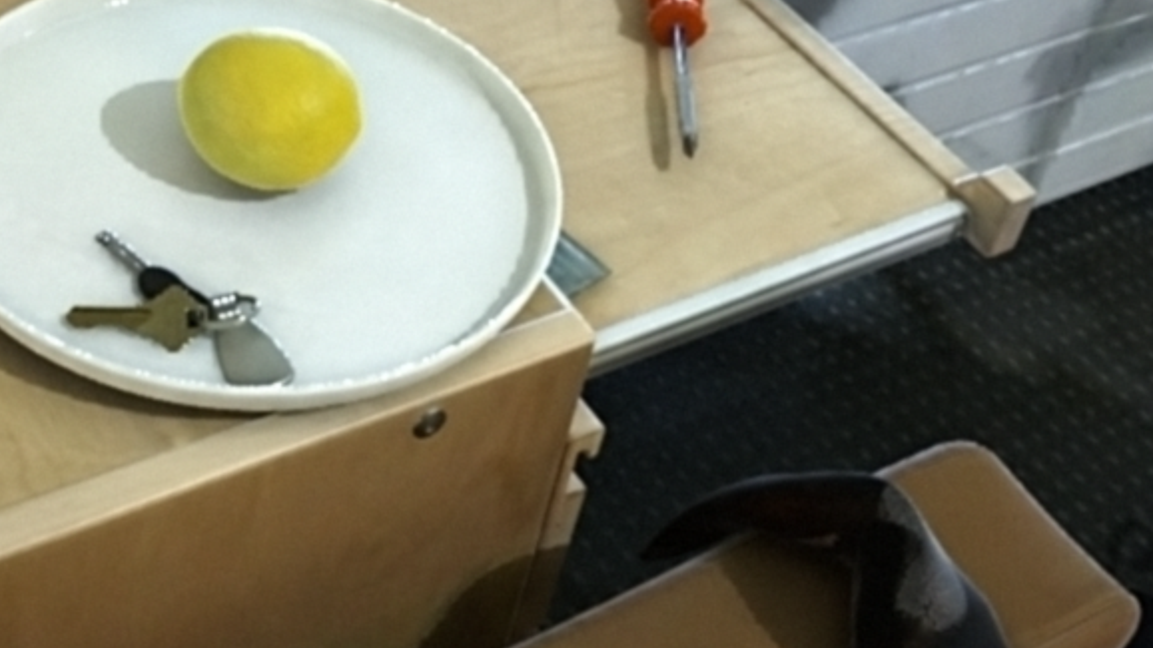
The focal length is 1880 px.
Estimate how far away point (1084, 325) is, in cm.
193.6
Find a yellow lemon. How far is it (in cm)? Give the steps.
Position in the image: (286, 112)
Edge pixels: (209, 45), (332, 169)
Size in pixels = sqrt((332 - 209)^2 + (169 - 45)^2) = 175 px
True size: about 7.1 cm
Distance = focal length * true size / size in pixels = 1880 * 7.1 / 175 = 76.3 cm
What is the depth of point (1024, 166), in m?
1.733
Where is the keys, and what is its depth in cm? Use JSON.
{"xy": [266, 365], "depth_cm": 70.2}
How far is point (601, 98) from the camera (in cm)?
94.2
